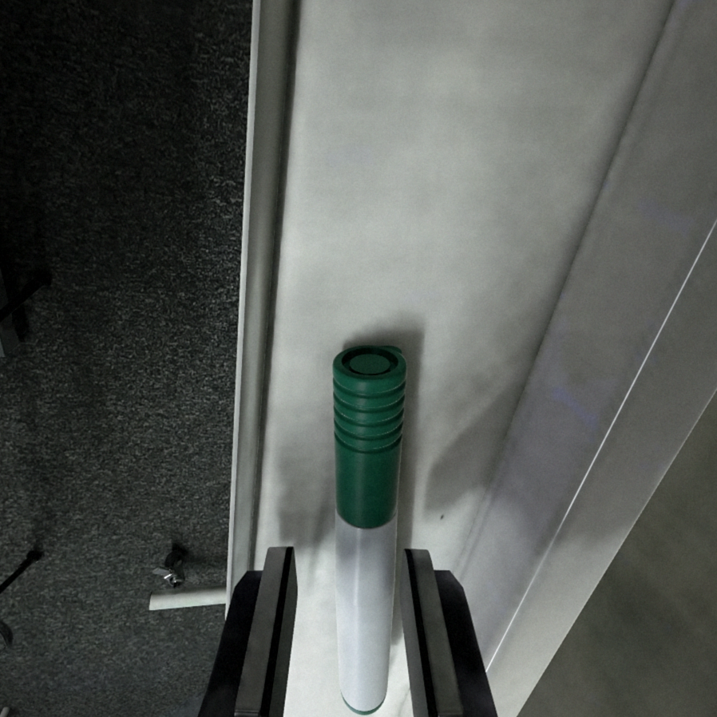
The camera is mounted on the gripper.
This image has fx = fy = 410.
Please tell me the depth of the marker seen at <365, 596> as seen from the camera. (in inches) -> 4.5 in
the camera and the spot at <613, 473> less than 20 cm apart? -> yes
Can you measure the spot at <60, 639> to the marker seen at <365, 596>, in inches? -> 56.0 in
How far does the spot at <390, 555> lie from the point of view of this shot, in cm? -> 11.2 cm
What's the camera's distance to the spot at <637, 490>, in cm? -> 10.1 cm
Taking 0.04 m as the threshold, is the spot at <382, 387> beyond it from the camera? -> yes
